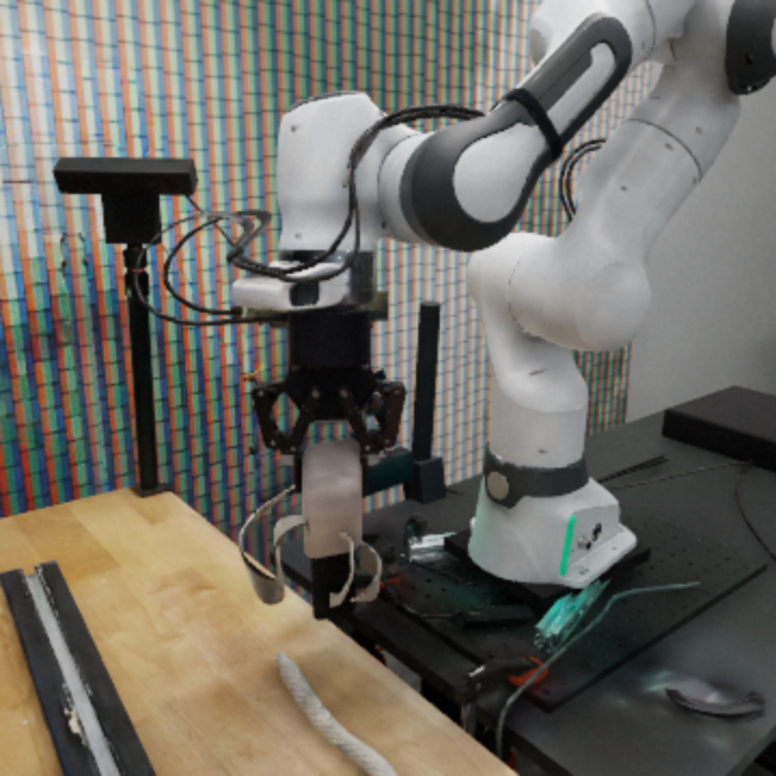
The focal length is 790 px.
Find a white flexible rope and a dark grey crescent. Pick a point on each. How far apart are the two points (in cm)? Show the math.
White flexible rope: at (324, 721), depth ≈ 74.6 cm
Dark grey crescent: at (755, 705), depth ≈ 78.0 cm
Gap across the image ≈ 42.2 cm
Depth gap = 78.0 − 74.6 = 3.4 cm
Distance = √(gap across the image² + depth gap²) = √(42.2² + 3.4²) = 42.3 cm
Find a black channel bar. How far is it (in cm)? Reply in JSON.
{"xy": [98, 729], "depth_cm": 74.3}
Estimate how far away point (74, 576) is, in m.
1.000
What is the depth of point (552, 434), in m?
0.880
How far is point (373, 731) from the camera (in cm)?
76.1
